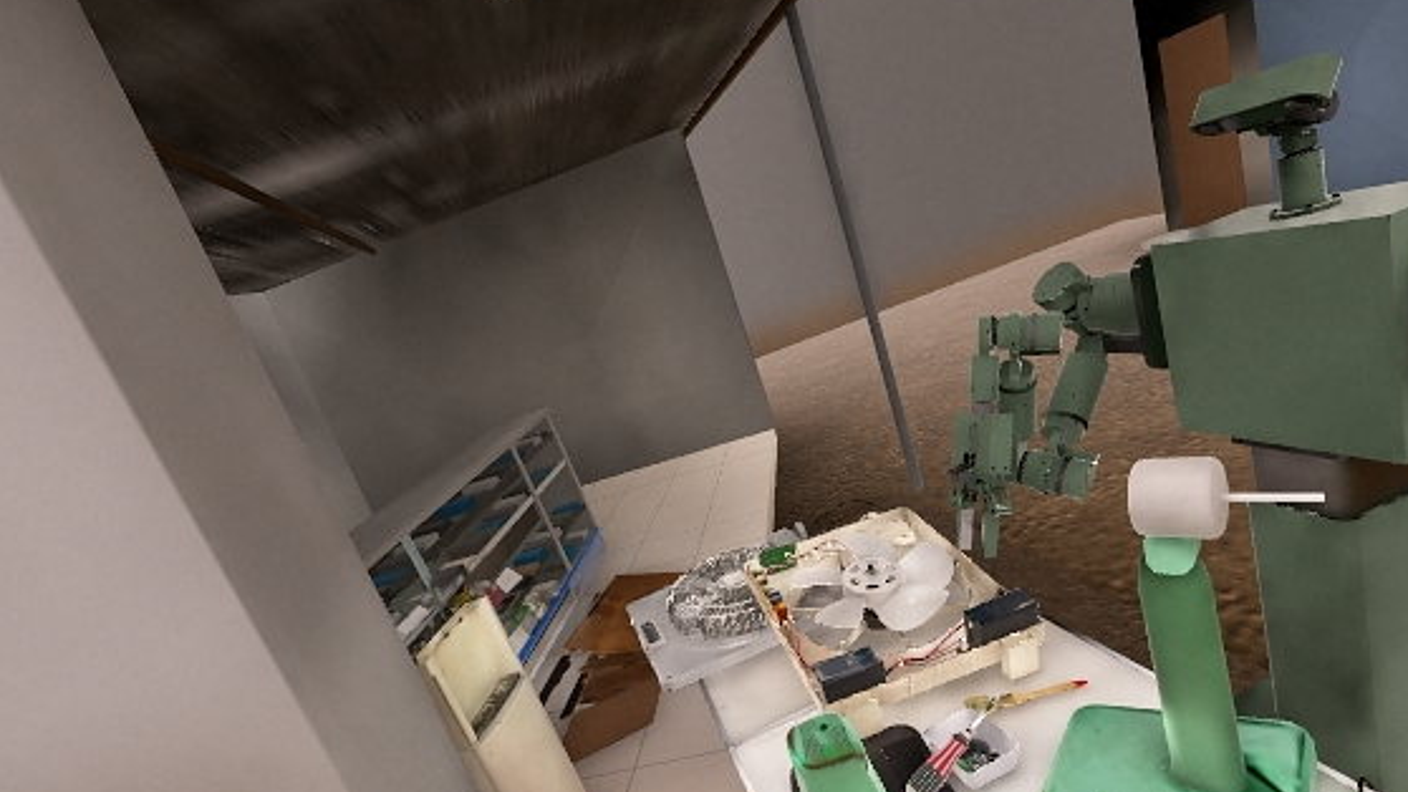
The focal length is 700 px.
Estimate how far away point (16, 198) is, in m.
0.78
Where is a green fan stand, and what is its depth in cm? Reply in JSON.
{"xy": [1252, 790], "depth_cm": 76.2}
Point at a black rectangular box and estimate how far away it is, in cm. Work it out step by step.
Position in the image: (1000, 614)
Opposite edges: (964, 631), (1036, 602)
Span in the image = sqrt((1036 - 964)^2 + (631 - 602)^2) = 78 px
True span: about 11.9 cm
Depth = focal length * true span / span in the image = 700 * 11.9 / 78 = 106.8 cm
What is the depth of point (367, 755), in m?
1.07
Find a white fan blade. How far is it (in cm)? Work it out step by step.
Position in the image: (924, 586)
Opposite edges: (792, 577), (948, 584)
Span in the image = sqrt((948 - 792)^2 + (584 - 577)^2) = 156 px
True span: about 27.2 cm
Depth = focal length * true span / span in the image = 700 * 27.2 / 156 = 122.1 cm
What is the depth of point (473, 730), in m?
1.69
